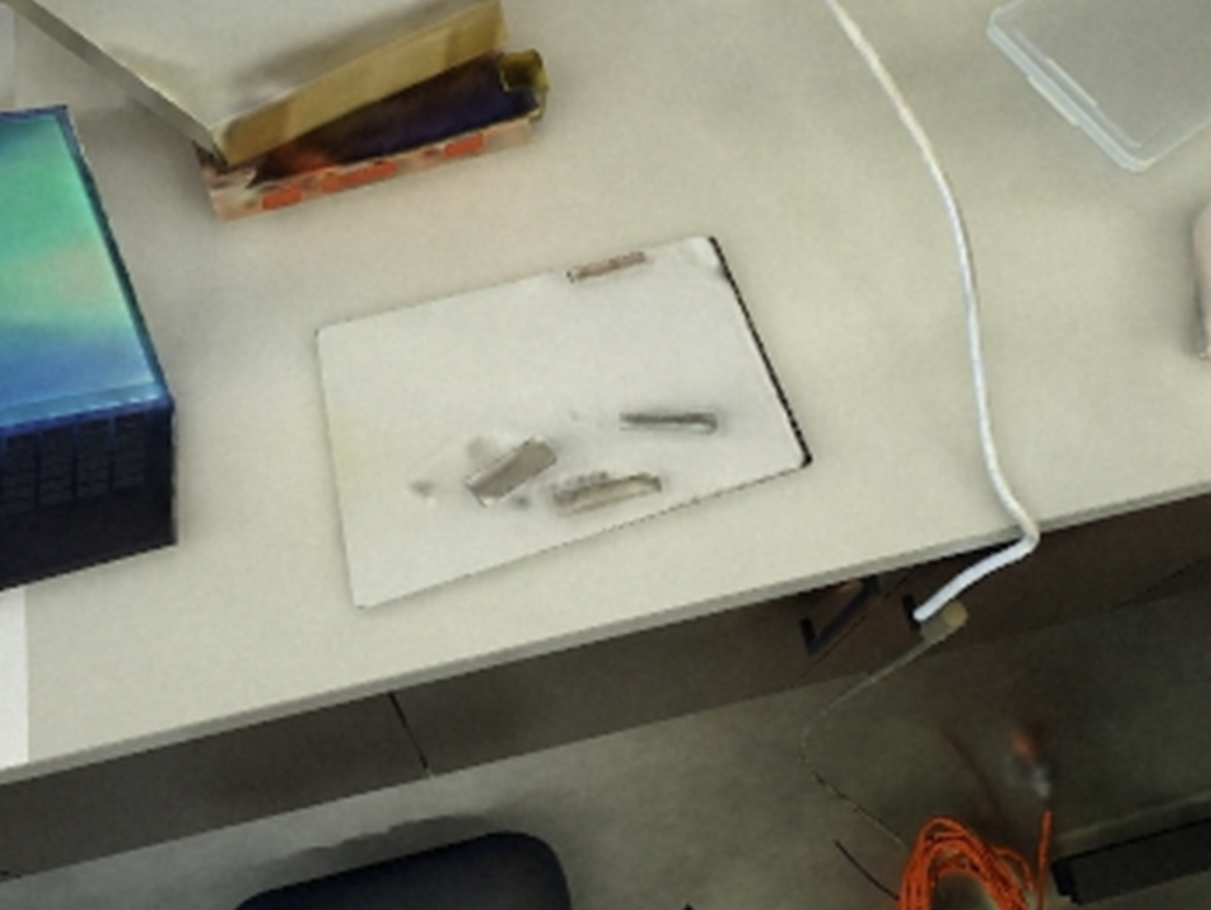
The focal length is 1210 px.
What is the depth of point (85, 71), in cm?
95.4
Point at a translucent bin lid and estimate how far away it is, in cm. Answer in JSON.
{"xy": [1139, 57], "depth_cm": 108.8}
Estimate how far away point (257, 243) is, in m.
0.903
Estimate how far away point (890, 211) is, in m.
0.985
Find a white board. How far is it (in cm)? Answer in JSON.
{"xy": [425, 526], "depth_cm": 81.3}
